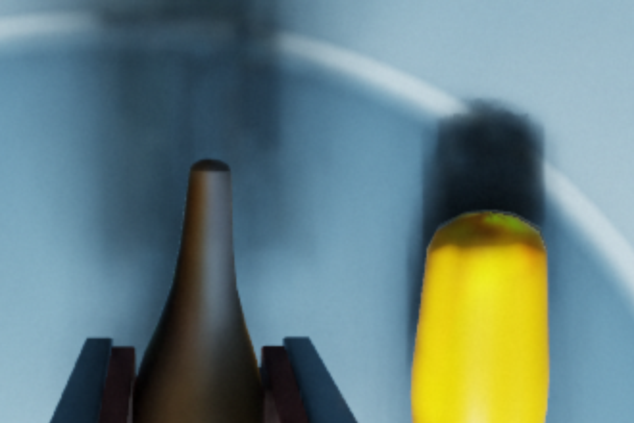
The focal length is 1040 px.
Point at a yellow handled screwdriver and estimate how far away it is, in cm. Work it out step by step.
Location: (463, 358)
Opposite edges: (411, 397), (547, 397)
Apparent size = 547 - 411 = 136 px
Real size ≈ 1.9 cm
Distance = focal length · real size / apparent size = 1040 · 1.9 / 136 = 14.5 cm
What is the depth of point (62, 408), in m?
0.112
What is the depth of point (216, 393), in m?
0.119
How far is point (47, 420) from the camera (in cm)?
16.6
